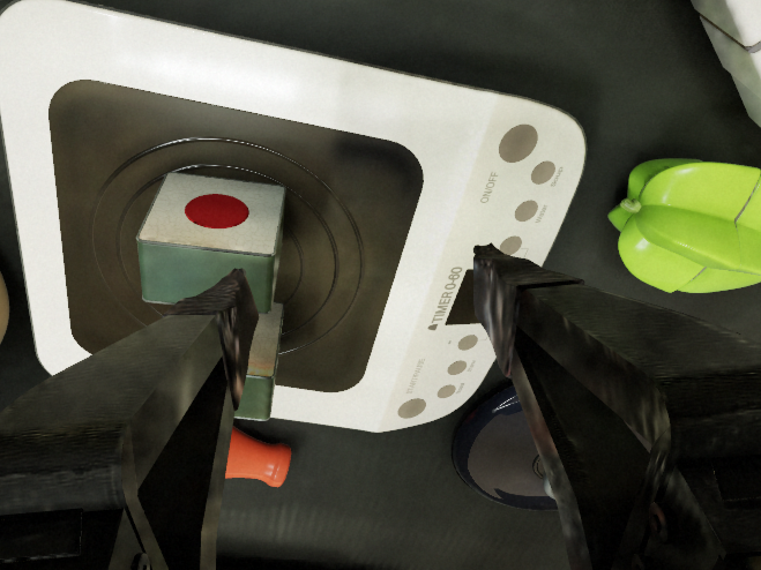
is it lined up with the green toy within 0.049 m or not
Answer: no
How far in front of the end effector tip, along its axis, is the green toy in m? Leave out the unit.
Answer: 0.053
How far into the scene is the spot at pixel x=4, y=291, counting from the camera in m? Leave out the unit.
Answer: 0.262
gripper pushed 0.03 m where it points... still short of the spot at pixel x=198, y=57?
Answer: yes
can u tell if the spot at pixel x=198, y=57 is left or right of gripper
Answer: left
